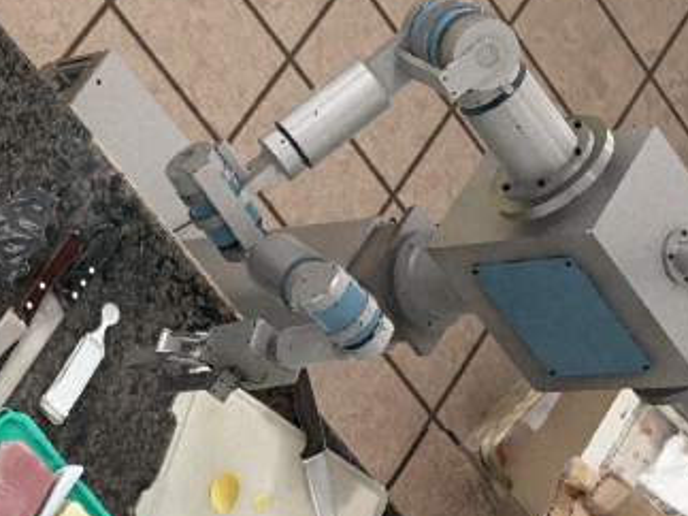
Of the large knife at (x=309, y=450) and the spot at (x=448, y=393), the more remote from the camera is the spot at (x=448, y=393).
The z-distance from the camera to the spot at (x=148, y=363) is 3.18 m.
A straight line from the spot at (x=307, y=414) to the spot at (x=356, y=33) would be 1.56 m long.
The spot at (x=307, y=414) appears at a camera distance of 3.48 m.
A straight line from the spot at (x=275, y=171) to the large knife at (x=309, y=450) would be 0.45 m long.
